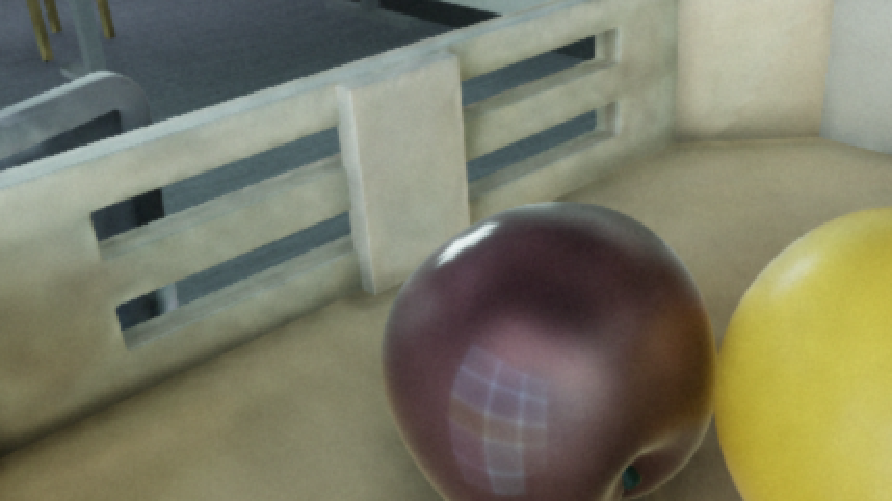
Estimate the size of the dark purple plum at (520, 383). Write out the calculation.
Actual size: about 4.9 cm
Edge pixels: (410, 455), (690, 274)
Size in the image = sqrt((690 - 410)^2 + (455 - 274)^2) = 333 px
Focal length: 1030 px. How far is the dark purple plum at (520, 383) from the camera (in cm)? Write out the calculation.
Depth = focal length * actual size / size in the image = 1030 * 4.9 / 333 = 15.2 cm
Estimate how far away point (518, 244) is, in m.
0.148
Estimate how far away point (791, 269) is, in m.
0.134
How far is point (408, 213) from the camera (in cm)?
23.5
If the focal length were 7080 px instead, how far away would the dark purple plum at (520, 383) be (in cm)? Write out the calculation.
Depth = focal length * actual size / size in the image = 7080 * 4.9 / 333 = 104.2 cm
